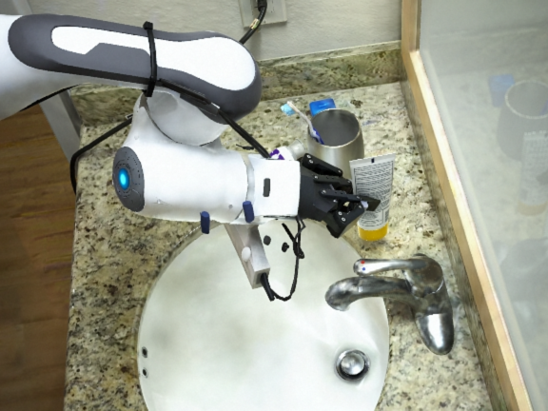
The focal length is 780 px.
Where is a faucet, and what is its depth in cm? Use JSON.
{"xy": [432, 332], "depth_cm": 104.9}
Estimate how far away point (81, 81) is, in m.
0.769
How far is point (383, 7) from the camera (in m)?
1.247
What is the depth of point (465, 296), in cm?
105.7
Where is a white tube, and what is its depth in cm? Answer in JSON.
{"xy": [371, 179], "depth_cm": 102.7}
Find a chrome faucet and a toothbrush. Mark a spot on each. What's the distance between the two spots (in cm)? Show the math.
Chrome faucet: at (430, 271), depth ≈ 100.8 cm
Toothbrush: at (289, 108), depth ≈ 108.6 cm
Difference in the image plane ≈ 28.8 cm
Depth difference = 108.6 − 100.8 = 7.8 cm
Distance = √(difference in the image plane² + depth difference²) = √(28.8² + 7.8²) = 29.8 cm
